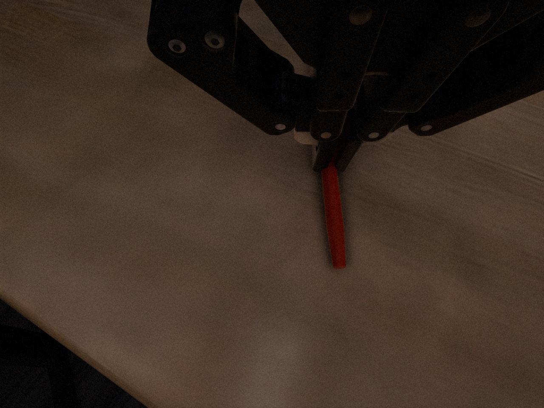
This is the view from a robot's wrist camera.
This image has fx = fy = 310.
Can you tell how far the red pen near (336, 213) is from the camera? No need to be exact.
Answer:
6 in
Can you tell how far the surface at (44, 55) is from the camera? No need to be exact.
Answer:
8 in
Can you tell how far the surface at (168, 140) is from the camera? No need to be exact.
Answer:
7 in
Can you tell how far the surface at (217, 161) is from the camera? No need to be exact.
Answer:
7 in
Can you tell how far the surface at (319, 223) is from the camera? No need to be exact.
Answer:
6 in
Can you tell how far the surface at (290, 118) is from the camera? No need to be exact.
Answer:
4 in
